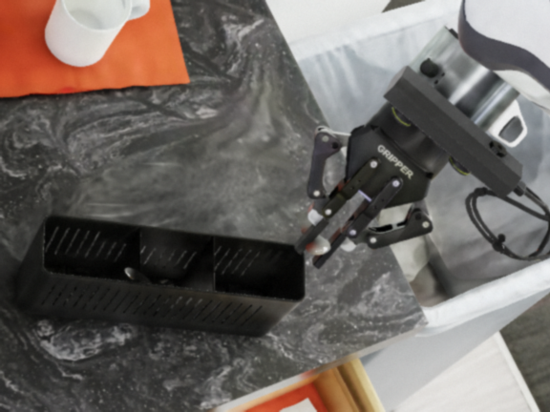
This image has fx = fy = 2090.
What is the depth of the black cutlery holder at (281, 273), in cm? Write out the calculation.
Real span ≈ 27.2 cm
Opposite edges: (21, 261), (306, 291)
Span in the image = sqrt((306 - 21)^2 + (291 - 261)^2) = 287 px
Depth = focal length * real span / span in the image = 2090 * 27.2 / 287 = 198.1 cm
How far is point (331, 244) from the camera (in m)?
1.788
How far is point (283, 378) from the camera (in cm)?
206.8
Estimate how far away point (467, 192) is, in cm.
271.5
